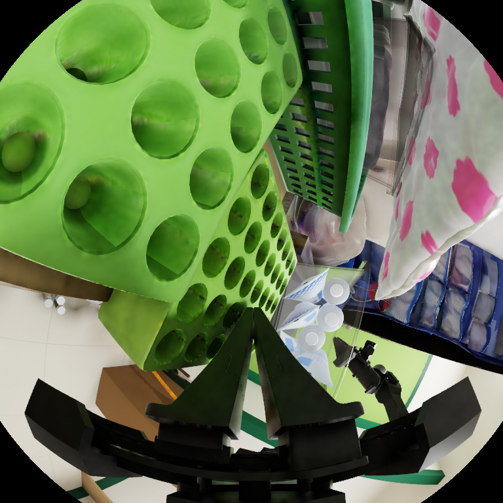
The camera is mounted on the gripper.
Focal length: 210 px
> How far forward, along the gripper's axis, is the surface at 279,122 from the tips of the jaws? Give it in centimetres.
6.3
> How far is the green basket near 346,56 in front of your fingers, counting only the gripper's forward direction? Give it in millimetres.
6
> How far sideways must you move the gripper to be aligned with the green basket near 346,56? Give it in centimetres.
right: 3.6
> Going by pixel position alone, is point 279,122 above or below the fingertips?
above
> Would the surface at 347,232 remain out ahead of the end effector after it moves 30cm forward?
no
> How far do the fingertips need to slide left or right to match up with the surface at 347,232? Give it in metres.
right: 0.140
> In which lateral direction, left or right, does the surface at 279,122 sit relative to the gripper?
right
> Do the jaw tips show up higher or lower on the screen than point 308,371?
higher
